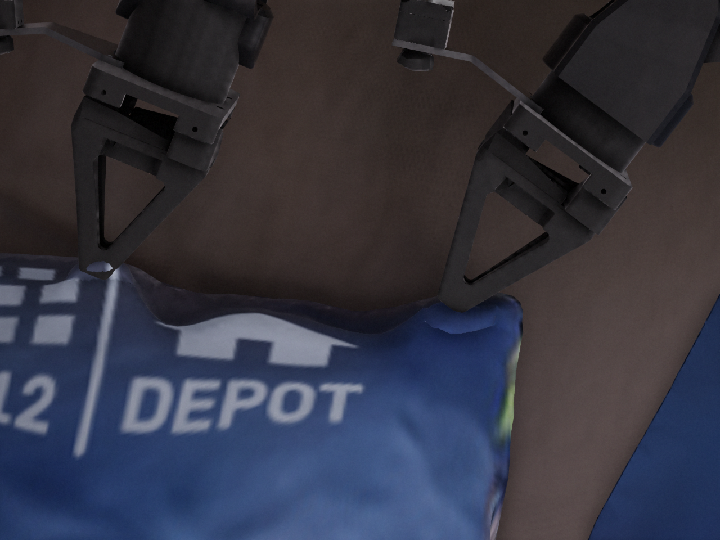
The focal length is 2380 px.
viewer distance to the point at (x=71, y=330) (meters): 1.15
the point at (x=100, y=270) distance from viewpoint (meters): 1.15
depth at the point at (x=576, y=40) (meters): 1.10
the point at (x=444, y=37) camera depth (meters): 1.13
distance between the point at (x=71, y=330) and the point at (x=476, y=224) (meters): 0.20
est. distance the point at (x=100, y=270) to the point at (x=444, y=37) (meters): 0.20
